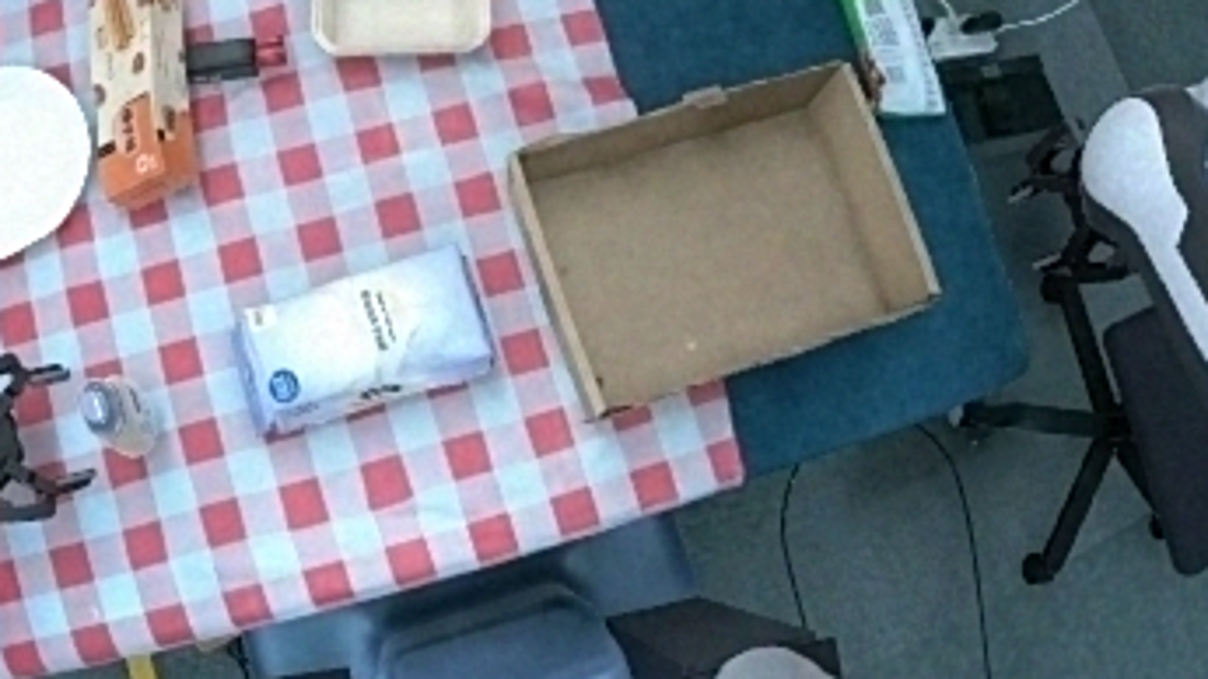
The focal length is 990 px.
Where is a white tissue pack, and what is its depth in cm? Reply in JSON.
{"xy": [348, 327], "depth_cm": 82.7}
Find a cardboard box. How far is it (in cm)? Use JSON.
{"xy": [796, 180], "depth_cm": 104.6}
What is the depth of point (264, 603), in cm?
84.6
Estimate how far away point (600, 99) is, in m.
1.026
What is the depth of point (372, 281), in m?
0.847
